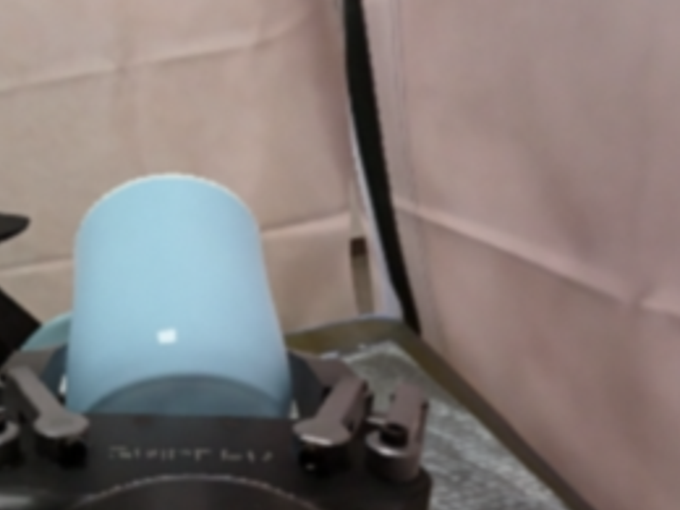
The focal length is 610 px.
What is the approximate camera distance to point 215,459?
11.6cm

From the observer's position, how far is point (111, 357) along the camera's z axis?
0.17m

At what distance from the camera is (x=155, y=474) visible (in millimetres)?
106

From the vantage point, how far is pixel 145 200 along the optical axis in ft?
0.72

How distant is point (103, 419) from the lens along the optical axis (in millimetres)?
125

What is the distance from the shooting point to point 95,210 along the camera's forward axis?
0.746 ft

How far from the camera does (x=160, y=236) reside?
205 mm

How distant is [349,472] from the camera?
12.1 cm

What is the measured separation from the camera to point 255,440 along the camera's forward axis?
5.01 inches
